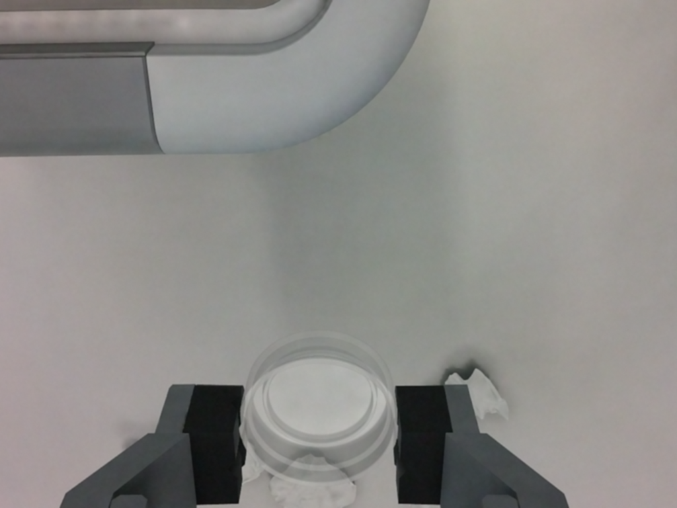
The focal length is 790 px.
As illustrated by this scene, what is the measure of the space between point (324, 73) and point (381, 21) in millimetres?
15

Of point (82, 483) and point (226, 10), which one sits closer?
point (82, 483)

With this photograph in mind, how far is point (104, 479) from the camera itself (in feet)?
0.432

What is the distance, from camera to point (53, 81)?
6.03 inches

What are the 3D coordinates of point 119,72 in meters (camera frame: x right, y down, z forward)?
(-0.042, -0.035, 0.153)

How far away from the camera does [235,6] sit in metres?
0.244

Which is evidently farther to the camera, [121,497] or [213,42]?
[213,42]

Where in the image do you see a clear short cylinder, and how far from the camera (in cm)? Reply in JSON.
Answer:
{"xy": [323, 381], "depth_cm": 16.5}

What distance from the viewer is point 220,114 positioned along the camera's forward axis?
0.514 feet

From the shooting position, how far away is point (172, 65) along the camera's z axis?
0.152 metres

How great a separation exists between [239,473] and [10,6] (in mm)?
171

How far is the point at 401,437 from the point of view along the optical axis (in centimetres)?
14.5

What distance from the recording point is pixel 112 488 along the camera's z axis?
0.130 m

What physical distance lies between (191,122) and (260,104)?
0.014 meters

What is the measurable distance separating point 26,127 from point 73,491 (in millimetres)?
73

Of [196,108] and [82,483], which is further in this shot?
[196,108]

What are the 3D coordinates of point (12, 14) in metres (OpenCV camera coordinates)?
(-0.065, -0.048, 0.157)

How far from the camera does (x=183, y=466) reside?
0.145m
